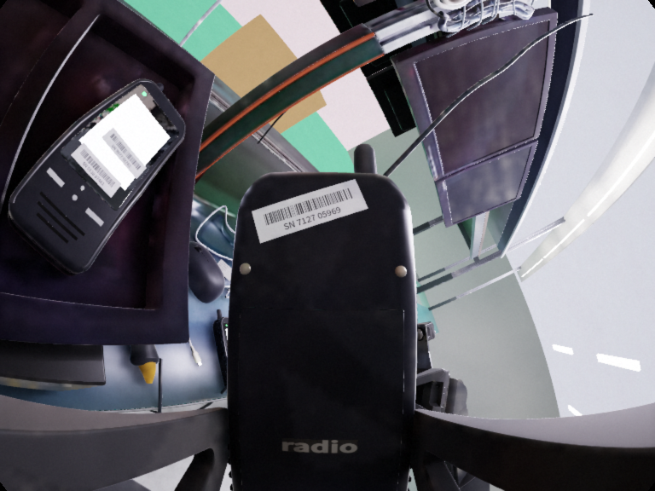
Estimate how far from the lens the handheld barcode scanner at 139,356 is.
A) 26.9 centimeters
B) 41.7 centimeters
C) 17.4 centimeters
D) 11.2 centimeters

A) 26.9 centimeters

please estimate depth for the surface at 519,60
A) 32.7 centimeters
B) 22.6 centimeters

A) 32.7 centimeters

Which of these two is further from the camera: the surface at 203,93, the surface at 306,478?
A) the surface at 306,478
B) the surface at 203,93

B) the surface at 203,93

